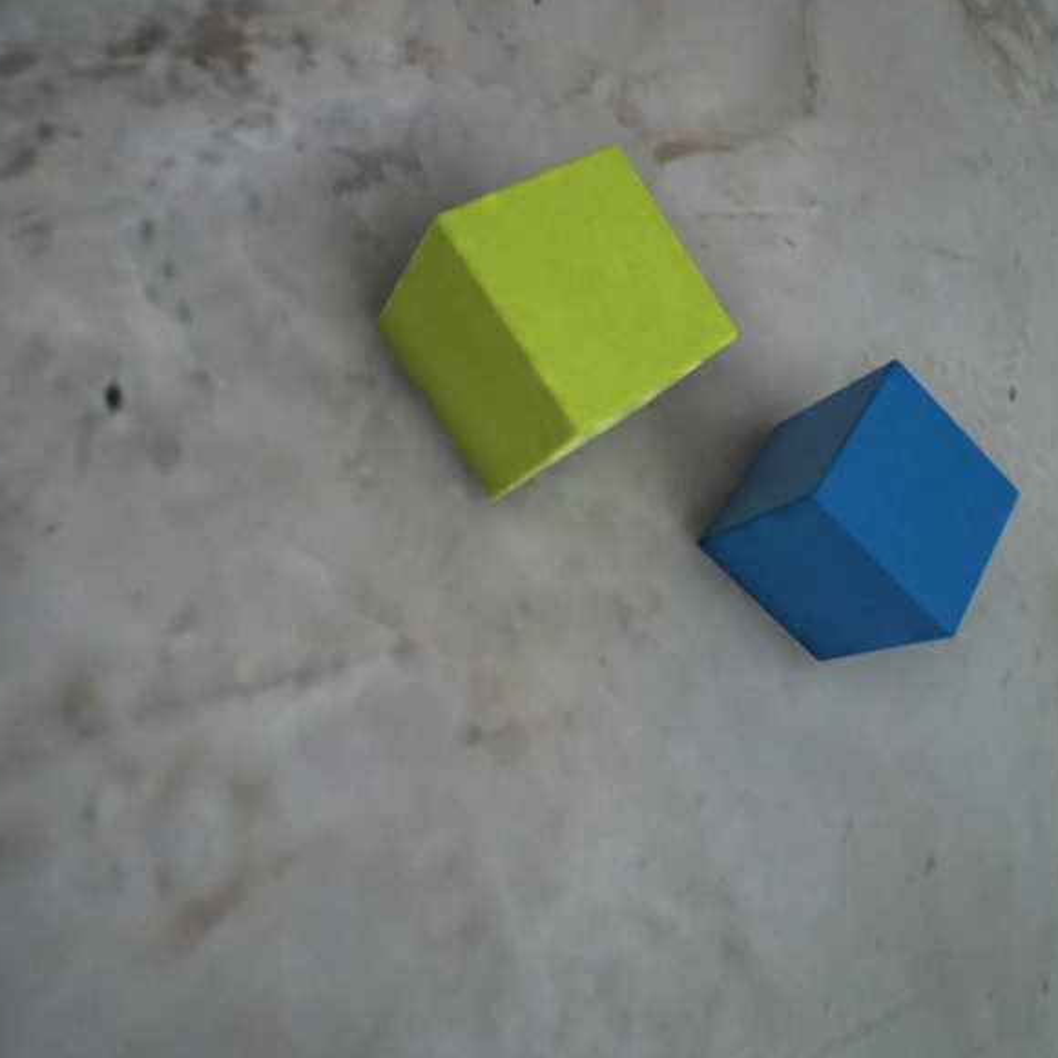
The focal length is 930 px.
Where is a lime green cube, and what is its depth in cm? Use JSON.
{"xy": [498, 314], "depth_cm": 10.6}
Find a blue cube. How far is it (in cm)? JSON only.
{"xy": [885, 511], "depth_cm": 12.7}
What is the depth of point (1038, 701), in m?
0.176
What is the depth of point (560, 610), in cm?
13.3
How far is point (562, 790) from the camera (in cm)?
12.7
